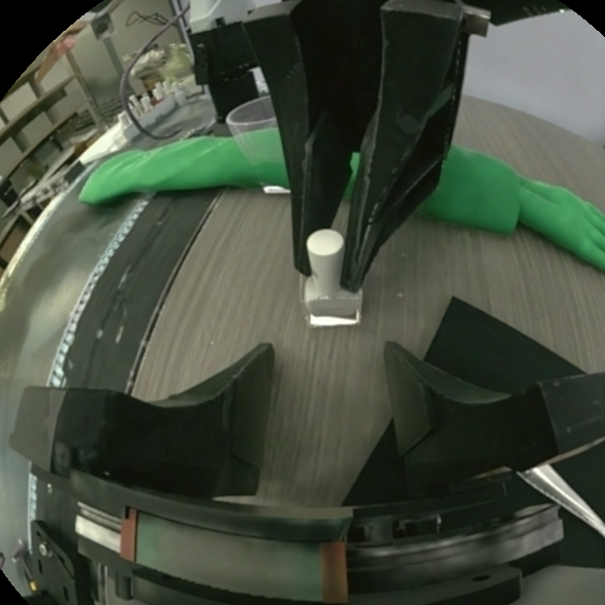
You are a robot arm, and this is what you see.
What is the depth value of the silver fork at pixel (556,485) (inches)? A rough figure will do. Tell me briefly. I'd say 3 in.
Could you estimate how far the spot at pixel (30,337) is from the camera (inches)? A rough figure will do. Tell me briefly. About 9 in.
Tell me the distance from the camera to the spot at pixel (116,189). Report lengths in inches. A rough figure will do. Tell me briefly. It's roughly 11 in from the lens.
Distance to the spot at pixel (225,144) exceeds distance to the spot at pixel (345,159) by how much (inches)? A rough figure will do. Tell me briefly. By about 4 in.
how far is it the spot at pixel (348,149) to the silver fork at pixel (556,485)
Report lengths in inches. A rough figure will do. Tell me briefly. They're about 9 in apart.
Quick sanity check: the spot at pixel (348,149) more than 10 in out from the camera? (Y/N) N
